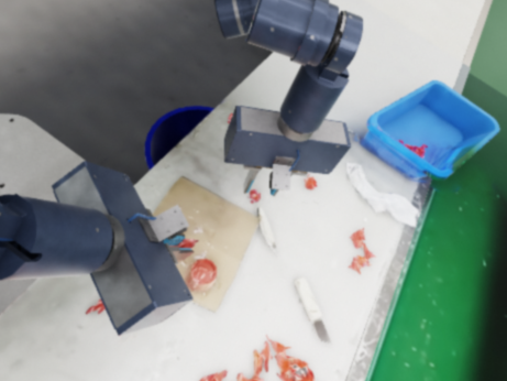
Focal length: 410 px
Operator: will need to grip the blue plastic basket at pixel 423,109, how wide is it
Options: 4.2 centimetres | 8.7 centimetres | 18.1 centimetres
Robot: 18.1 centimetres
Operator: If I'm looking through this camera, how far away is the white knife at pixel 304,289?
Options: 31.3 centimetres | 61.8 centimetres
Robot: 61.8 centimetres
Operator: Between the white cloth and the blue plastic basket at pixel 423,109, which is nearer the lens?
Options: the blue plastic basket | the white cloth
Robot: the white cloth
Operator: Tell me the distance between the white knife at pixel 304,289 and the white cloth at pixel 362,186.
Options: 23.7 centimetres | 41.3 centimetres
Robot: 23.7 centimetres
